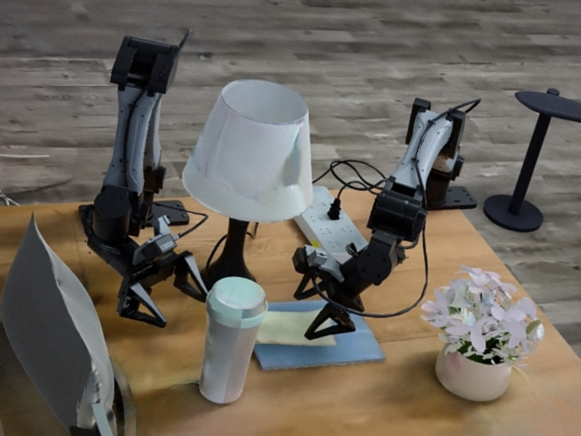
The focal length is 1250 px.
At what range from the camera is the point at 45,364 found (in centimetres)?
179.5

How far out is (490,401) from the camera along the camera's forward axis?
2.065 metres

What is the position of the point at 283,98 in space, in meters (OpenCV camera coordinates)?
(-0.012, -0.200, 2.090)

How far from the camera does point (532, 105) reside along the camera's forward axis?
12.191ft

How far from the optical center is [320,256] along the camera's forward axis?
1992 mm

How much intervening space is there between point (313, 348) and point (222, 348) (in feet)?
0.833

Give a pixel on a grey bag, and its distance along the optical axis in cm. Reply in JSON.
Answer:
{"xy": [60, 311], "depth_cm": 180.2}

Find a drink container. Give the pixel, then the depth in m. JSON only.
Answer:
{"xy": [225, 372], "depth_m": 1.901}

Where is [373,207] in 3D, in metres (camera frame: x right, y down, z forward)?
(0.134, -0.017, 2.023)

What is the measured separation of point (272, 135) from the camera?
6.454ft

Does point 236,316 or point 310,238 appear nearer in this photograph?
point 236,316

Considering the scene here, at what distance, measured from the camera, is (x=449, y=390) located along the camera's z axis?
2.061 metres

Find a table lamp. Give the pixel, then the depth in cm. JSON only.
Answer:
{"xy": [243, 178], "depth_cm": 199.0}

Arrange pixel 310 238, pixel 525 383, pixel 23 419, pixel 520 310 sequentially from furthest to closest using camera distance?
pixel 310 238
pixel 525 383
pixel 520 310
pixel 23 419

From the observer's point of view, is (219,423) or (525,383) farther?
(525,383)

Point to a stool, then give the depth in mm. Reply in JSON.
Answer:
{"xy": [563, 110], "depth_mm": 3718}

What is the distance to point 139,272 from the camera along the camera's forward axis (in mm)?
1954

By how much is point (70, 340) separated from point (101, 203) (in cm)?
27.1

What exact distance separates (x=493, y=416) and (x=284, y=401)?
348 mm

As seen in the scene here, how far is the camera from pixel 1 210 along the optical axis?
89.21 inches

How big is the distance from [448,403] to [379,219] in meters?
0.324
